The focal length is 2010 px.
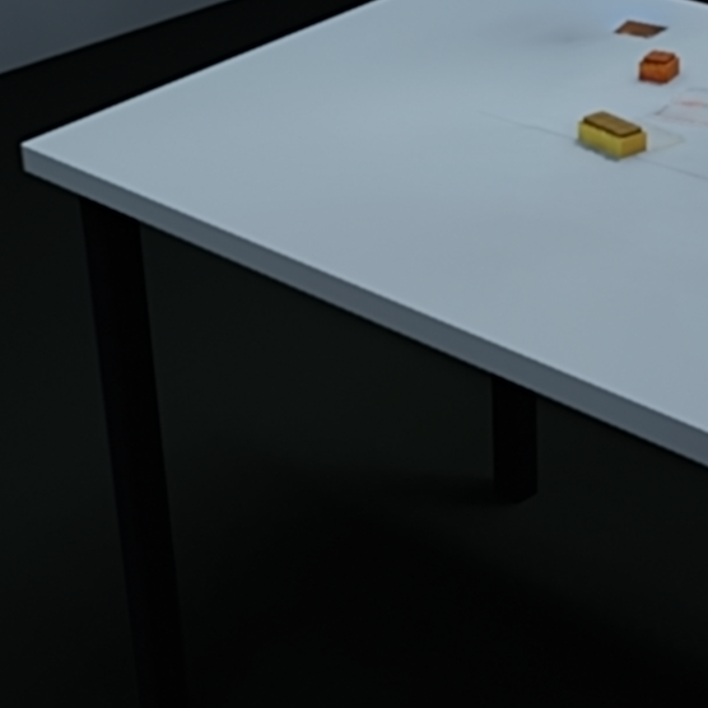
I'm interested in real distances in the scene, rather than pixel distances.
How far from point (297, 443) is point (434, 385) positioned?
254 millimetres

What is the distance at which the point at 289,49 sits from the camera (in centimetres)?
220.9

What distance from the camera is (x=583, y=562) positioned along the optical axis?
8.508 ft

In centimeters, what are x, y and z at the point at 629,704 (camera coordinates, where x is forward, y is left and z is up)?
(233.9, -31.6, -40.2)

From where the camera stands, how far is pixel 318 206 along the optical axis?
6.003 feet

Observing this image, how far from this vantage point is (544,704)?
2345 mm

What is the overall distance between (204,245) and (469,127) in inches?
12.49

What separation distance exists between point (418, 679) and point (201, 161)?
2.510ft

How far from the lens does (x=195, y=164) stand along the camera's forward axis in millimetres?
1931

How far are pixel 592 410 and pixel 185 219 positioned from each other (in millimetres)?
483

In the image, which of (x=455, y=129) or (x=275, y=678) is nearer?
(x=455, y=129)

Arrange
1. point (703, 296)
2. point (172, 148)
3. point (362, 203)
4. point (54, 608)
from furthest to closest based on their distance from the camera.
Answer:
1. point (54, 608)
2. point (172, 148)
3. point (362, 203)
4. point (703, 296)

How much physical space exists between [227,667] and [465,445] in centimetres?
58.4

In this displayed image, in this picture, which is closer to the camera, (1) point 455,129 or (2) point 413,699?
(1) point 455,129

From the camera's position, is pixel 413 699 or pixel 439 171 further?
pixel 413 699

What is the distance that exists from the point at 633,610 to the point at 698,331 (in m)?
0.97

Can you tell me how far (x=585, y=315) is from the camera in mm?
1618

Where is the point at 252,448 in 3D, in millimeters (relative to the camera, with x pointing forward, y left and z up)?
(2878, 145, -135)

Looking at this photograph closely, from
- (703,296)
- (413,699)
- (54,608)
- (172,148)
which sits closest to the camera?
(703,296)

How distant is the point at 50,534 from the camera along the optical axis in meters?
2.71

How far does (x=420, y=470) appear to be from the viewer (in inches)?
110.45

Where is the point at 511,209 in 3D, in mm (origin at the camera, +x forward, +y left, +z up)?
(1804, -141, 130)

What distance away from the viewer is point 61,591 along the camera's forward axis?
2.59 metres
